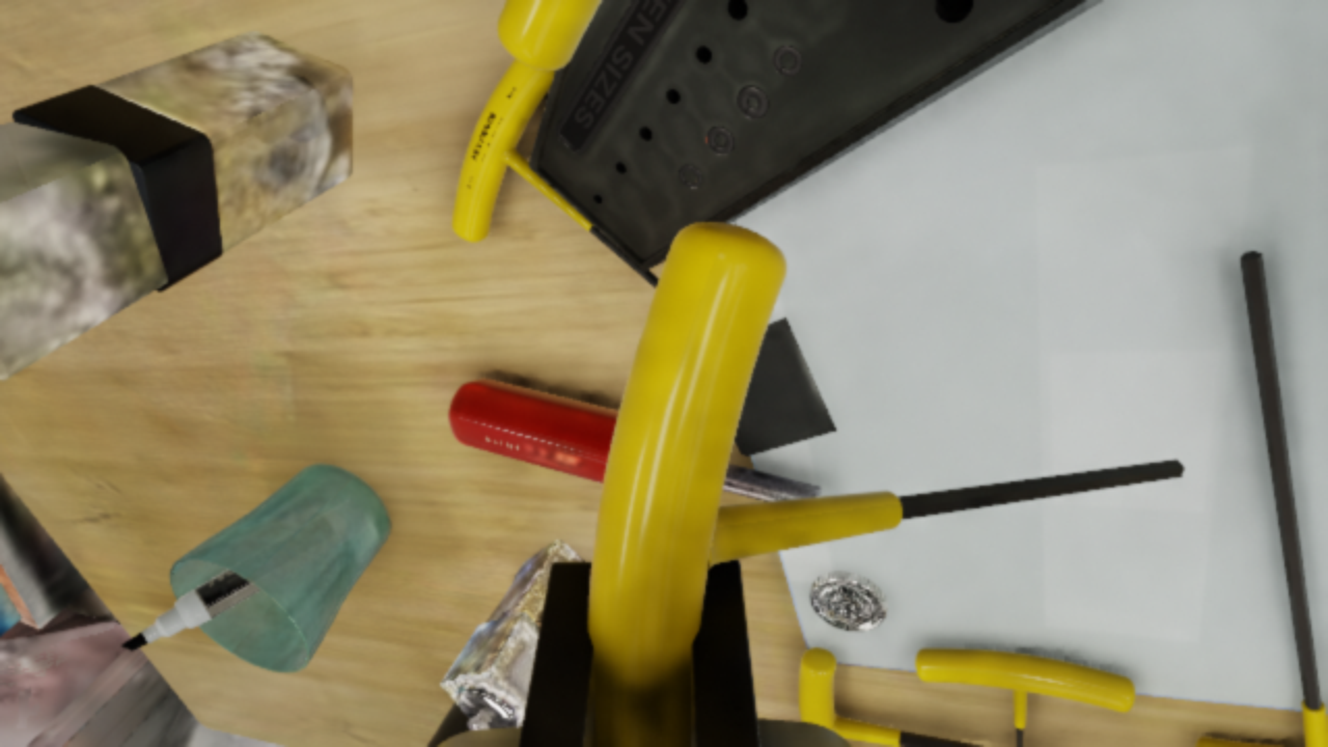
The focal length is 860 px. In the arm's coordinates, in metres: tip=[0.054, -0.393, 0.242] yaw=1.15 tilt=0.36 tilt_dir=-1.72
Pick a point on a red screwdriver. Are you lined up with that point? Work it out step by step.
Red screwdriver: pixel (486, 422)
Going straight down, the gripper lands at: (852, 177)
Offset right in the image ≈ -0.129 m
Offset up in the image ≈ -0.114 m
Image right, in the arm's axes = (cos(yaw), sin(yaw)) = (cos(1.15), sin(1.15)) = (0.408, 0.913)
Image up, in the arm's axes = (-sin(yaw), cos(yaw)) = (-0.913, 0.408)
Move = offset right × image right + offset up × image up = -0.129 × (0.408, 0.913) + (-0.114) × (-0.913, 0.408) = (0.051, -0.164) m
New position = tip + move = (0.054, -0.393) + (0.051, -0.164) = (0.105, -0.557) m
Distance to move = √(0.051² + (-0.164)²) = 0.172 m
Lined up (within 0.02 m)? 0.172 ≥ 0.02, so no
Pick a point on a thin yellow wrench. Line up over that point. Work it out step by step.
Thin yellow wrench: pixel (970, 671)
Going straight down, the gripper lands at: (852, 177)
Offset right in the image ≈ 0.074 m
Offset up in the image ≈ -0.195 m
Image right, in the arm's axes = (cos(yaw), sin(yaw)) = (cos(1.15), sin(1.15)) = (0.408, 0.913)
Image up, in the arm's axes = (-sin(yaw), cos(yaw)) = (-0.913, 0.408)
Move = offset right × image right + offset up × image up = 0.074 × (0.408, 0.913) + (-0.195) × (-0.913, 0.408) = (0.208, -0.012) m
New position = tip + move = (0.054, -0.393) + (0.208, -0.012) = (0.262, -0.405) m
Distance to move = √(0.208² + (-0.012)²) = 0.208 m
Already lined up (within 0.02 m)? 0.208 ≥ 0.02, so no
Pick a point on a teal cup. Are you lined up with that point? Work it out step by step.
Teal cup: pixel (312, 567)
Going straight down, the gripper lands at: (852, 177)
Offset right in the image ≈ -0.216 m
Offset up in the image ≈ -0.201 m
Image right, in the arm's axes = (cos(yaw), sin(yaw)) = (cos(1.15), sin(1.15)) = (0.408, 0.913)
Image up, in the arm's axes = (-sin(yaw), cos(yaw)) = (-0.913, 0.408)
Move = offset right × image right + offset up × image up = -0.216 × (0.408, 0.913) + (-0.201) × (-0.913, 0.408) = (0.095, -0.279) m
New position = tip + move = (0.054, -0.393) + (0.095, -0.279) = (0.149, -0.672) m
Distance to move = √(0.095² + (-0.279)²) = 0.295 m
Lined up (within 0.02 m)? 0.295 ≥ 0.02, so no
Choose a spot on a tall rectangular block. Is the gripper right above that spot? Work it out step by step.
Tall rectangular block: pixel (100, 187)
Going straight down, the gripper lands at: (852, 177)
Offset right in the image ≈ -0.184 m
Offset up in the image ≈ 0.011 m
Image right, in the arm's axes = (cos(yaw), sin(yaw)) = (cos(1.15), sin(1.15)) = (0.408, 0.913)
Image up, in the arm's axes = (-sin(yaw), cos(yaw)) = (-0.913, 0.408)
Move = offset right × image right + offset up × image up = -0.184 × (0.408, 0.913) + 0.011 × (-0.913, 0.408) = (-0.085, -0.164) m
New position = tip + move = (0.054, -0.393) + (-0.085, -0.164) = (-0.031, -0.557) m
Distance to move = √((-0.085)² + (-0.164)²) = 0.185 m
Lined up (within 0.02 m)? 0.185 ≥ 0.02, so no
